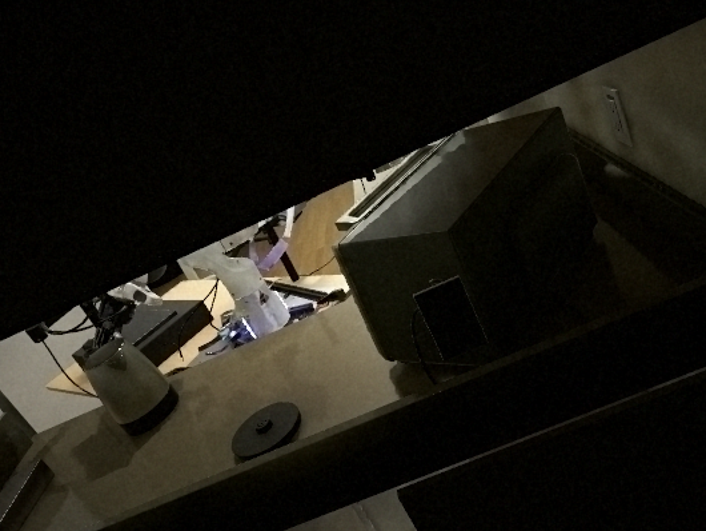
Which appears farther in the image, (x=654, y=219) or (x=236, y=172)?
(x=654, y=219)

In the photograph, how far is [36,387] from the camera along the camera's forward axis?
10.255ft

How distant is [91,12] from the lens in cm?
65.0

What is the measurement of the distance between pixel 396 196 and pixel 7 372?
8.561 ft

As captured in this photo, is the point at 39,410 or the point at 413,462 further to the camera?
the point at 39,410

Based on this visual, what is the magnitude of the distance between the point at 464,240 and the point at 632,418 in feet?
1.147

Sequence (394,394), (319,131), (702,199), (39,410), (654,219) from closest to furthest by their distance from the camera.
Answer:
1. (319,131)
2. (702,199)
3. (394,394)
4. (654,219)
5. (39,410)

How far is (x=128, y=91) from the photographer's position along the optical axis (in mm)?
680

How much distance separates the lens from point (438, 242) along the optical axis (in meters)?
0.886

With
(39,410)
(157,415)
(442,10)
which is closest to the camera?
(442,10)

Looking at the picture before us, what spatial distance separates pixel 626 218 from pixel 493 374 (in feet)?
1.963

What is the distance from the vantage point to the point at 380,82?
678mm

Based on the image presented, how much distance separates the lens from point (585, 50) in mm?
666

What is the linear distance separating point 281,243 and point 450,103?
5.131 feet

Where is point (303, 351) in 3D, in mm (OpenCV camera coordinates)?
(-109, 189, 1378)

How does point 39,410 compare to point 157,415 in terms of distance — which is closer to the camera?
point 157,415

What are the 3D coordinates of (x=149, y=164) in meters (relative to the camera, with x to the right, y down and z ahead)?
(-0.227, -0.113, 0.712)

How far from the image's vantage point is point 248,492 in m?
0.916

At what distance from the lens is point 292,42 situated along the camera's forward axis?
26.05 inches

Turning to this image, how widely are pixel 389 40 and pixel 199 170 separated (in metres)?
0.255

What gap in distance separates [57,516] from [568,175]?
1157 millimetres

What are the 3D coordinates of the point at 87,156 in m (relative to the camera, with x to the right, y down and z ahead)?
(-0.294, -0.120, 0.708)

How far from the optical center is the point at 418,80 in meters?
0.678
